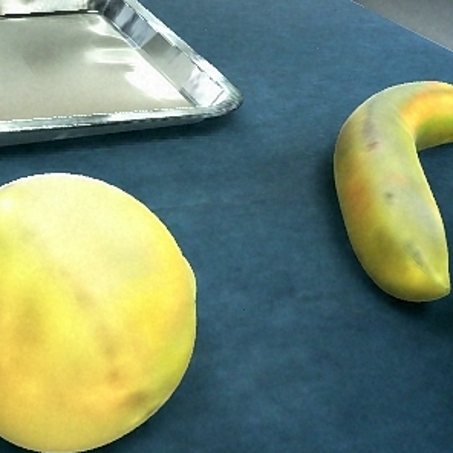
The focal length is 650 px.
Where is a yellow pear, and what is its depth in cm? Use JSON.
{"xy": [91, 328], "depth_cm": 14.9}
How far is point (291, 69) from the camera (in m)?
0.449
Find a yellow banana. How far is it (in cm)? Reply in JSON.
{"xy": [409, 239], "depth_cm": 23.6}
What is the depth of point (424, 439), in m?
0.198
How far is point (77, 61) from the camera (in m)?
0.433
